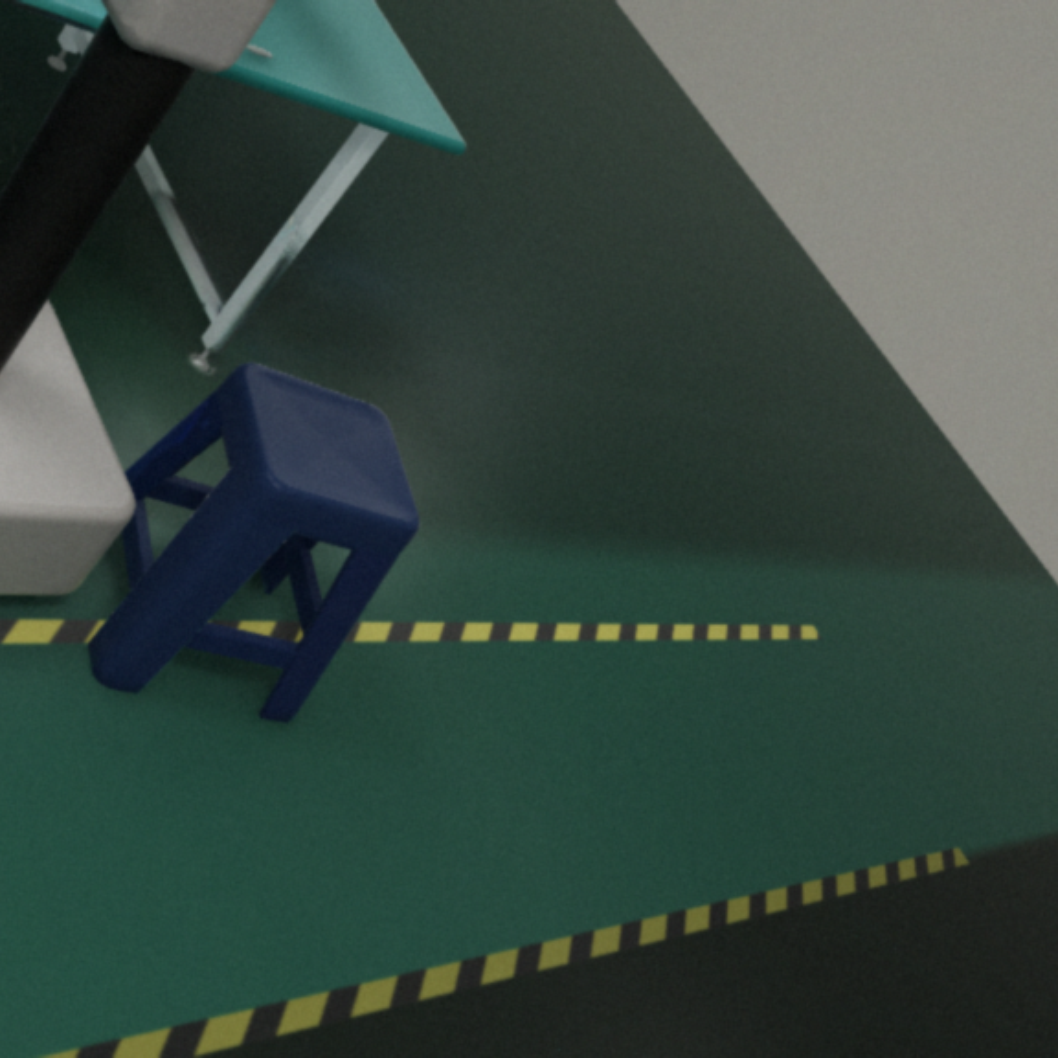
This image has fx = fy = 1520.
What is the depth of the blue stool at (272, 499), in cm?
246.8
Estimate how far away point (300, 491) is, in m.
2.264
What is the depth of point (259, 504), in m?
2.256
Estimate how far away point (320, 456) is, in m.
2.363
